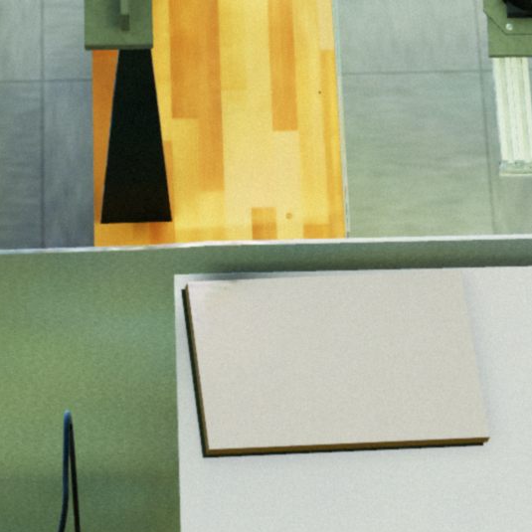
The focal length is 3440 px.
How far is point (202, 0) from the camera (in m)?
4.18
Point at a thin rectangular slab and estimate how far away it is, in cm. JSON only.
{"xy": [387, 343], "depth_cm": 372.6}
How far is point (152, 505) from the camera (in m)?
4.28
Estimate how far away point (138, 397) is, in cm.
410.5
